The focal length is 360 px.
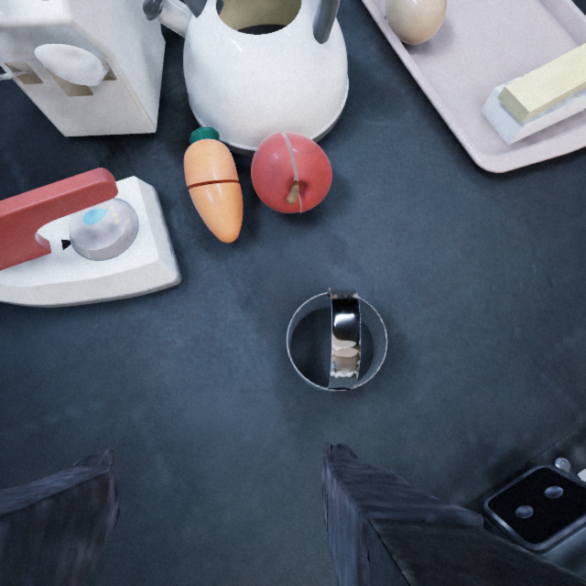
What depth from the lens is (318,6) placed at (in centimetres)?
20.6

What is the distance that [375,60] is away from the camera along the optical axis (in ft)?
0.958

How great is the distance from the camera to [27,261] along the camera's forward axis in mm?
219

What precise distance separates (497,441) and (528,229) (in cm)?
14.4

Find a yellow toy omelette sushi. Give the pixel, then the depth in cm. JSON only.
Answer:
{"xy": [529, 95], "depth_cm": 23.6}

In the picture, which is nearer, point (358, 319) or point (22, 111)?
point (358, 319)

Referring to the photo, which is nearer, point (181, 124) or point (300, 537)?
point (300, 537)

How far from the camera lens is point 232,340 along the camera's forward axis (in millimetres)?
232

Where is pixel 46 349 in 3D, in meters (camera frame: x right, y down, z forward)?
(-0.162, 0.037, 0.233)

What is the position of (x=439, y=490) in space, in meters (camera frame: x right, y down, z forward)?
(0.084, 0.113, 0.204)

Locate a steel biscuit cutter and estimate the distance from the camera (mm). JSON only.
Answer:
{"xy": [341, 369], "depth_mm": 160}

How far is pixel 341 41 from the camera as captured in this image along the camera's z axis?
238 mm

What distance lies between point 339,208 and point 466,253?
0.093 meters

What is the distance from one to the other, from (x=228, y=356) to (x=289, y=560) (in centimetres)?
11.9

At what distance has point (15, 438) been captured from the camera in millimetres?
219

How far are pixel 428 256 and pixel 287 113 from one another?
0.134 m

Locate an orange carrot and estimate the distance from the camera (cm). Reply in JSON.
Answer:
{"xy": [221, 188], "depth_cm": 22.6}

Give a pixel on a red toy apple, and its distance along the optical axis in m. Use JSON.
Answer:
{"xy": [298, 177], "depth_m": 0.215}

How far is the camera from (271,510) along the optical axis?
8.04 inches

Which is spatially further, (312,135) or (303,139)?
(312,135)

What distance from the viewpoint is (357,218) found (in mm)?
253
